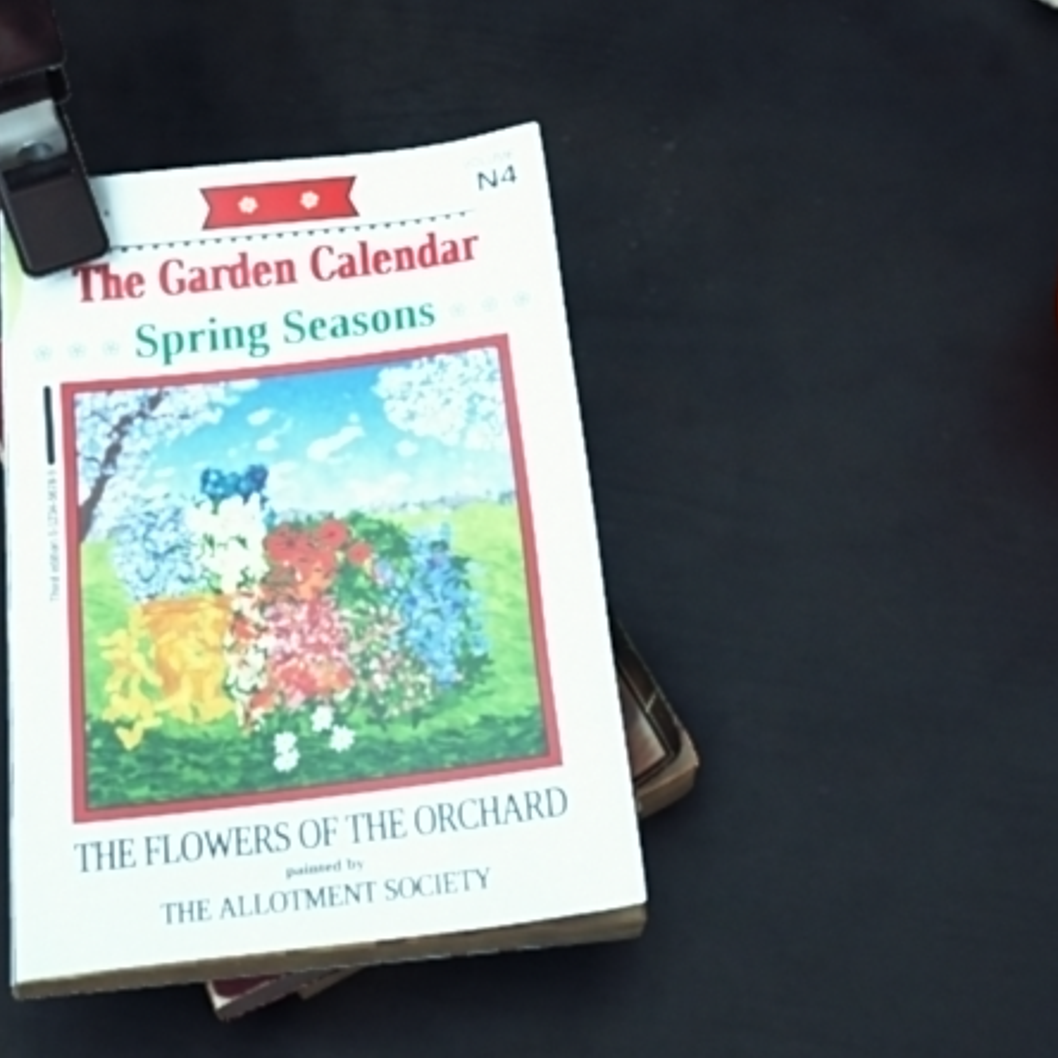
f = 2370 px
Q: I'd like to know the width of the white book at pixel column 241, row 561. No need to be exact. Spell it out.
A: Thirteen centimetres
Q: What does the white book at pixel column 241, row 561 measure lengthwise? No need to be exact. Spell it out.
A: Nineteen centimetres
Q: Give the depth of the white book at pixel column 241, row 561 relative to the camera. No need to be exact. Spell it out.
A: Fifty-four centimetres
